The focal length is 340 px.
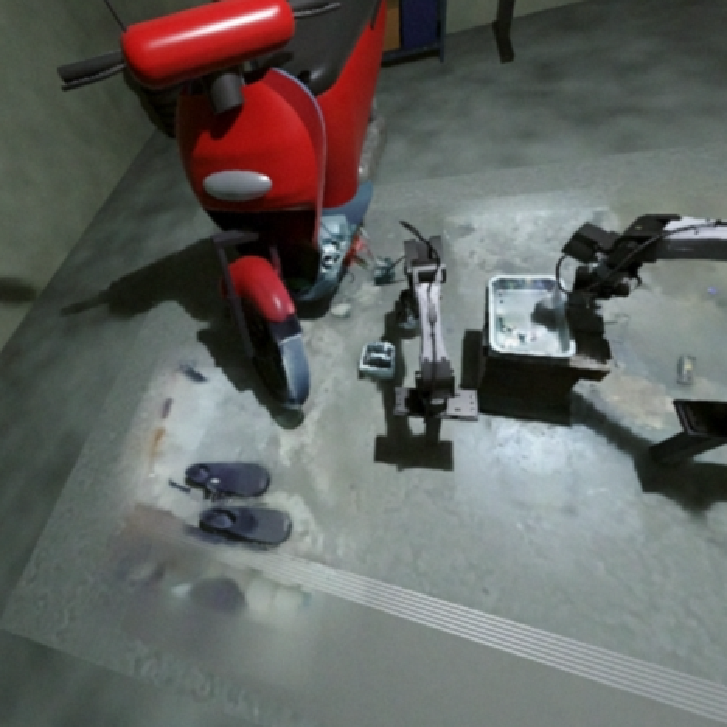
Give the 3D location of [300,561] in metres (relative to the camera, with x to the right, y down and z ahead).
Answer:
(-0.213, 0.607, 1.081)

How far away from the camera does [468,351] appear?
1.35m

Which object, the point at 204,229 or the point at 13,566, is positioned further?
the point at 204,229

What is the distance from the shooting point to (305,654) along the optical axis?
0.98 metres

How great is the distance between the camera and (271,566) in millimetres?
1081

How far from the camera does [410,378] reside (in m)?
1.33

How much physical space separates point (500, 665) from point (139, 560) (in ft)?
3.69

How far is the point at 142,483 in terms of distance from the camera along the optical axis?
124.5 centimetres

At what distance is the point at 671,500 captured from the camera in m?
1.08

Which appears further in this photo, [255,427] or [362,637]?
[255,427]

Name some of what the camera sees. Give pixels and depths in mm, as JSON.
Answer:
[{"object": "dark purple-grey shoe", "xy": [230, 522], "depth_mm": 1136}, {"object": "silver tray", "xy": [533, 320], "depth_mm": 1028}]

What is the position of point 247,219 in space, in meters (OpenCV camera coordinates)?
(-0.405, -0.493, 1.078)

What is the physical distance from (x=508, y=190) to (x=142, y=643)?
2307 millimetres

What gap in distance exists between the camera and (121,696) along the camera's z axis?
96.5 cm

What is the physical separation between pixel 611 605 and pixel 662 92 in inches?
92.76

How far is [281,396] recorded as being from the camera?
3.950ft

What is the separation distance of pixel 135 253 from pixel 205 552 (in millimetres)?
1813

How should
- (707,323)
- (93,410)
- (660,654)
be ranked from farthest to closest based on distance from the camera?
(93,410), (707,323), (660,654)
